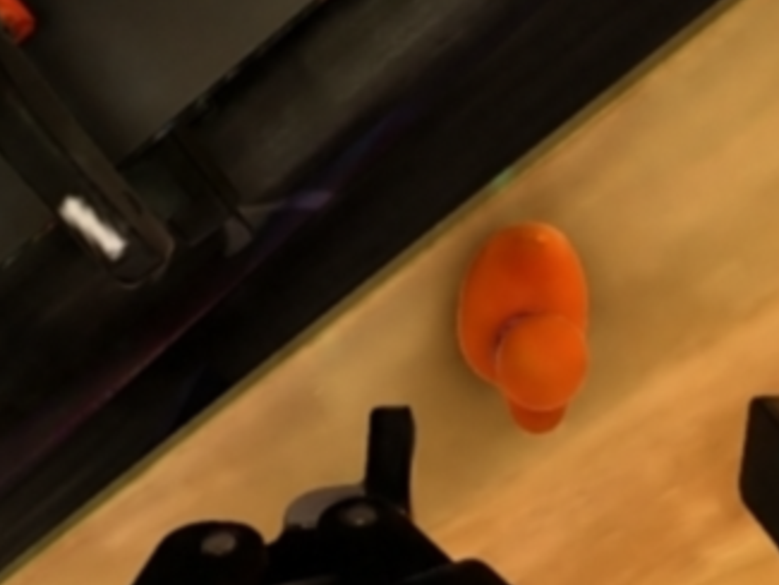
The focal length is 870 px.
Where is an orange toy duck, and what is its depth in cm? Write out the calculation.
Position in the image: (540, 281)
Edges: (522, 222), (522, 428)
Apparent size = 428 - 222 = 206 px
Physical size ≈ 5.4 cm
Depth = focal length · physical size / apparent size = 870 · 5.4 / 206 = 22.8 cm
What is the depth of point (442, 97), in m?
0.93
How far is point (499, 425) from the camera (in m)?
0.28
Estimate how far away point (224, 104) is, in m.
0.93
